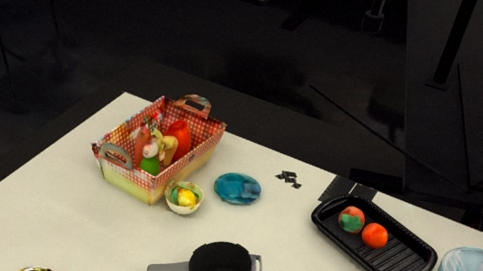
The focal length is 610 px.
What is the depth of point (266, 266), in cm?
119.0
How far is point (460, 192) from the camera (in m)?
1.365
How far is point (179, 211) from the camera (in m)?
1.267
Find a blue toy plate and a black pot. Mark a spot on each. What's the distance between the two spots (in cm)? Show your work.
Blue toy plate: pixel (233, 186), depth ~ 135.4 cm
Black pot: pixel (218, 266), depth ~ 115.4 cm
Difference in the image plane ~ 17.2 cm
Depth difference = 135.4 - 115.4 = 20.0 cm
Distance = sqrt(difference in the image plane**2 + depth difference**2) = sqrt(17.2**2 + 20.0**2) = 26.4 cm
